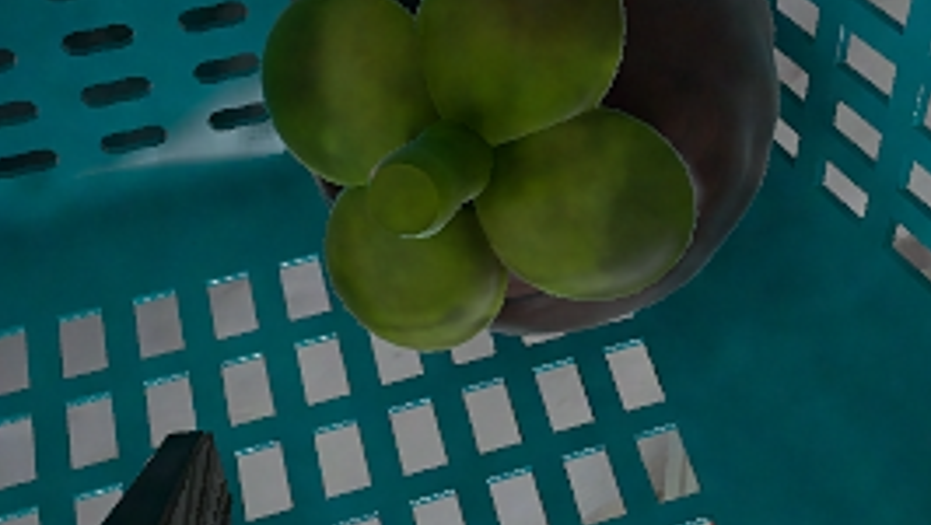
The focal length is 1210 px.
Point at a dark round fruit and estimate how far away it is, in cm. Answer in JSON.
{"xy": [526, 50], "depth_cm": 11.5}
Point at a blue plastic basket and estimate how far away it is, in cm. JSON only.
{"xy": [796, 316], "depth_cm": 17.1}
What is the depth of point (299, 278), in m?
0.206
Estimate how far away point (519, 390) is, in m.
0.170
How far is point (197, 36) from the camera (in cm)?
16.6
